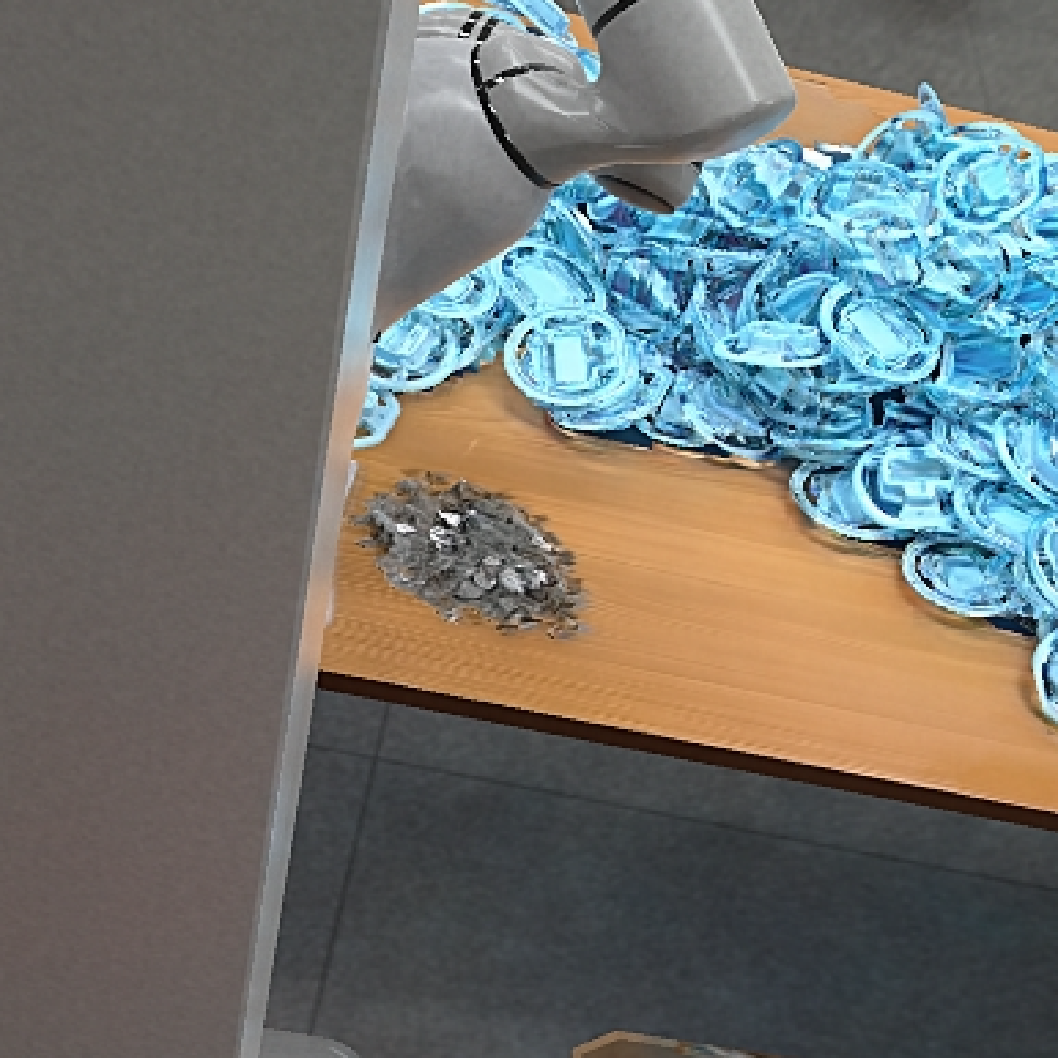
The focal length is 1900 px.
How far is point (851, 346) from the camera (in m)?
1.534
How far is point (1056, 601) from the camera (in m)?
1.439
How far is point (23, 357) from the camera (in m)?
0.782
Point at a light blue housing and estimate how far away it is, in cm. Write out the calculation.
Pixel: (955, 272)
Edges: (921, 259), (1016, 295)
Span in pixels = √((1016 − 921)² + (295 − 259)²) = 102 px
True span ≈ 8.4 cm
Depth = focal length × true span / span in pixels = 1900 × 8.4 / 102 = 156.5 cm
